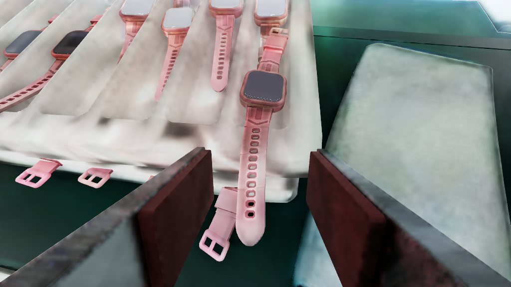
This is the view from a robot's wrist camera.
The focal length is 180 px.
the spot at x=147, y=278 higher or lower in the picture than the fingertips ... lower
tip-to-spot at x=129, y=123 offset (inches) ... 4.5 left; 0.4 up; 3.1 forward
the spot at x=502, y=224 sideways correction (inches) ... 7.6 right
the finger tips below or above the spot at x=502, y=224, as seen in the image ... above
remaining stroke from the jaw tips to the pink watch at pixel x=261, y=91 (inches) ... 4.0
